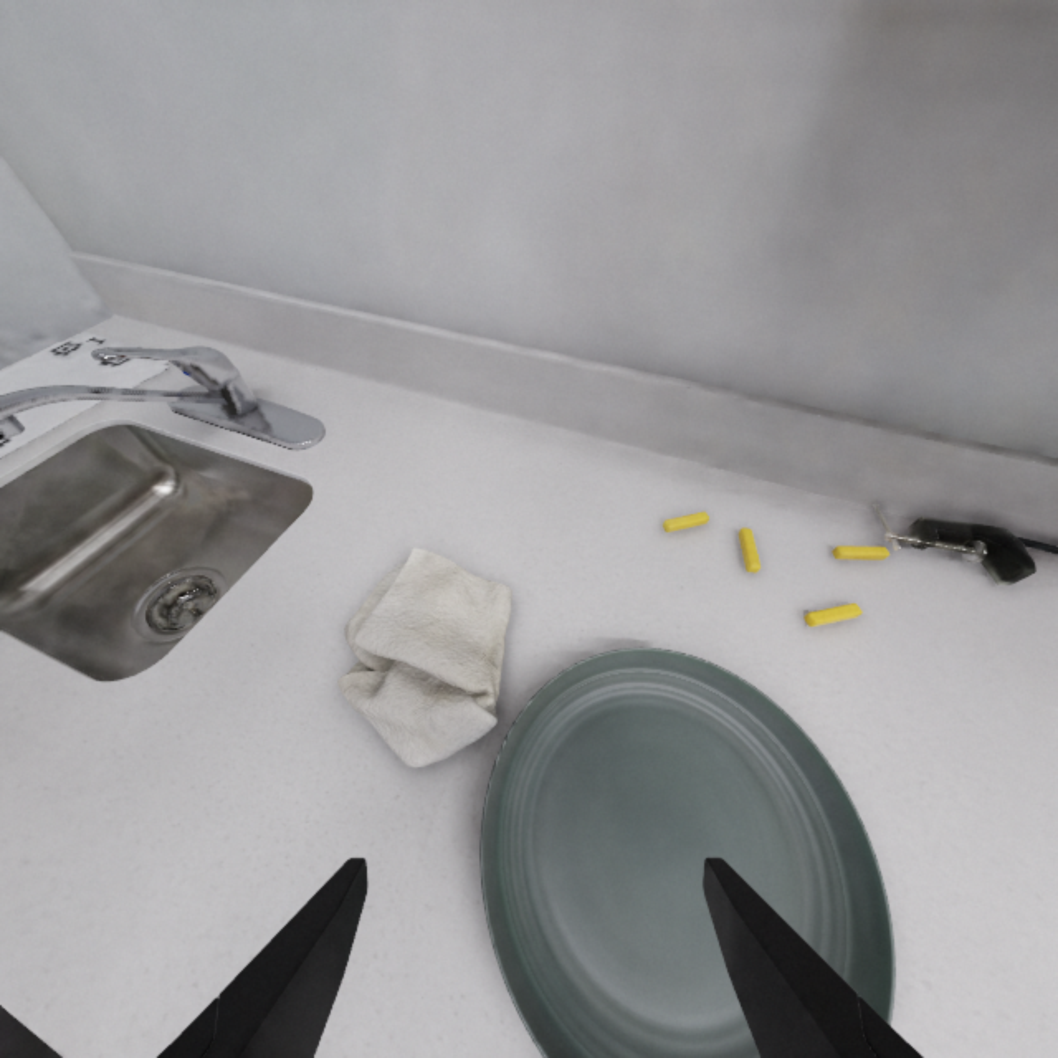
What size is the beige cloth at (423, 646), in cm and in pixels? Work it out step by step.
Actual size ≈ 18.1 cm
Edge pixels: (409, 766), (435, 553)
Size in pixels = √((435 − 409)² + (766 − 553)²) = 215 px
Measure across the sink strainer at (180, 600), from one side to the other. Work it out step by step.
Actual size ≈ 5.9 cm
Edge pixels: (168, 588), (198, 618)
Size in pixels = √((198 − 168)² + (618 − 588)²) = 42 px
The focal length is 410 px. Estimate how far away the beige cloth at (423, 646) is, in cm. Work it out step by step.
Depth = focal length × actual size ÷ size in pixels = 410 × 18.1 ÷ 215 = 34.5 cm
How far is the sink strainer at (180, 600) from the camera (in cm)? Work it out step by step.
Depth = focal length × actual size ÷ size in pixels = 410 × 5.9 ÷ 42 = 57.6 cm
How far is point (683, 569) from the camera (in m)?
0.429
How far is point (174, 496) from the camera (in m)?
0.678
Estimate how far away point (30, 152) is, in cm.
57.0
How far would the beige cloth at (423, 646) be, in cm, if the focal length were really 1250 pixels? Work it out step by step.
Depth = focal length × actual size ÷ size in pixels = 1250 × 18.1 ÷ 215 = 105.2 cm
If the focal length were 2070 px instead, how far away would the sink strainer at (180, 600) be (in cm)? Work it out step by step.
Depth = focal length × actual size ÷ size in pixels = 2070 × 5.9 ÷ 42 = 290.8 cm
